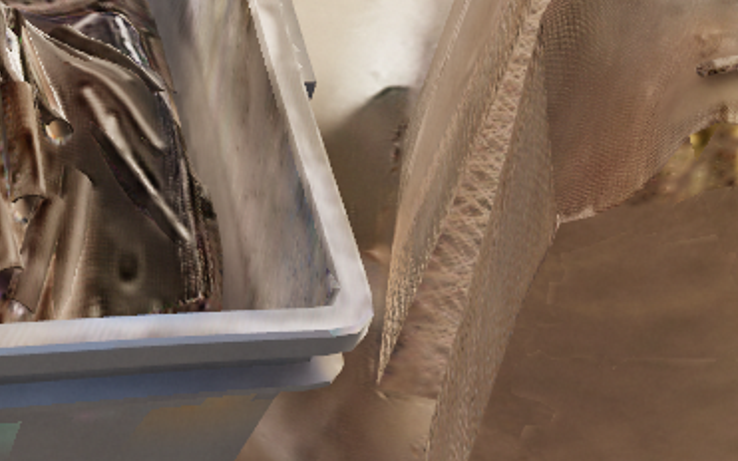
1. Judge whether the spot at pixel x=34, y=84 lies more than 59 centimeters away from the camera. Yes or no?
yes
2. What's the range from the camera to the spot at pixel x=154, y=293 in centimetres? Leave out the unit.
75.3
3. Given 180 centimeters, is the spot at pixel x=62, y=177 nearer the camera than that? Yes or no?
yes
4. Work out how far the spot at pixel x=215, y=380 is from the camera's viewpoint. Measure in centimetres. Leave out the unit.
66.5
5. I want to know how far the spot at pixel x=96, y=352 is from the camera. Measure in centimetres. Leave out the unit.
61.9
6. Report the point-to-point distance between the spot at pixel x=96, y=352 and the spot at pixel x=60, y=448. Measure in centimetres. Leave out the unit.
10.3
